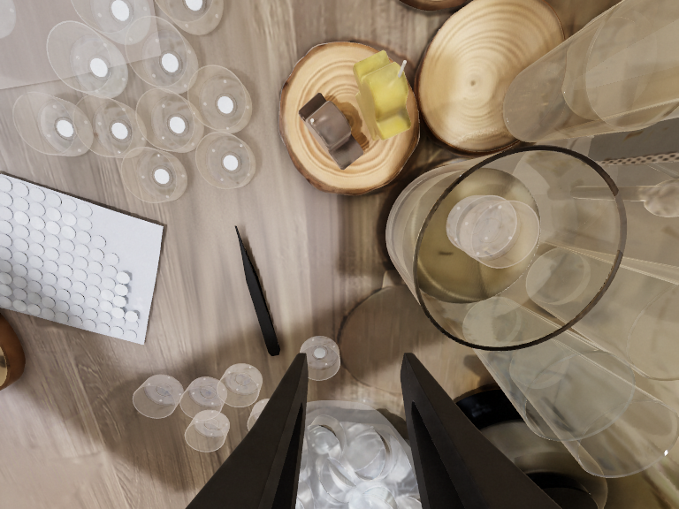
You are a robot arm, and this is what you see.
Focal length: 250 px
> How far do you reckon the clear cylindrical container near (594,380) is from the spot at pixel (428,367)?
The distance is about 115 mm.
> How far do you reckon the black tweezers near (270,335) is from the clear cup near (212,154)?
The distance is about 153 mm.
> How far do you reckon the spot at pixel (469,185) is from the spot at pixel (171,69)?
The distance is about 209 mm.
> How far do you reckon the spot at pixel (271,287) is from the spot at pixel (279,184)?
The distance is about 86 mm.
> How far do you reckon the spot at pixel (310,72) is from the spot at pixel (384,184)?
The distance is about 88 mm.
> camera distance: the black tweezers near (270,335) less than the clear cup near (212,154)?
nope
